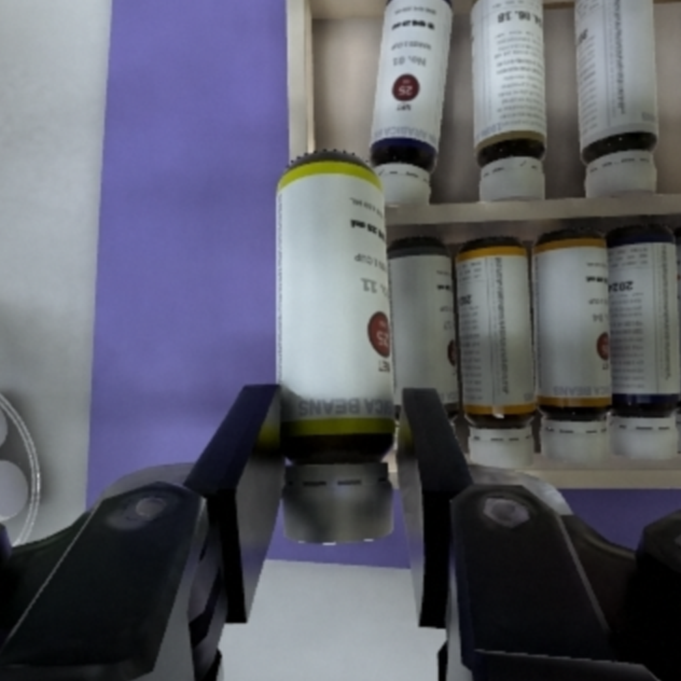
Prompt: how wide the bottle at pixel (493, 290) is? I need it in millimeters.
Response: 24 mm

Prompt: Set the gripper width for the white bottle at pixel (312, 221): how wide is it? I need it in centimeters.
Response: 2.3 cm

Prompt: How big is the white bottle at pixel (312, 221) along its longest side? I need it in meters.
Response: 0.063 m

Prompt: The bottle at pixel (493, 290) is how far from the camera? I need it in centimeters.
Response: 16.0 cm

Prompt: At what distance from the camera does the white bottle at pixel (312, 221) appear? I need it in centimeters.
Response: 9.7 cm

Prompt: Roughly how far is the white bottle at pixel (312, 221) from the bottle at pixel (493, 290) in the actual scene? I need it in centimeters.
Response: 8.3 cm

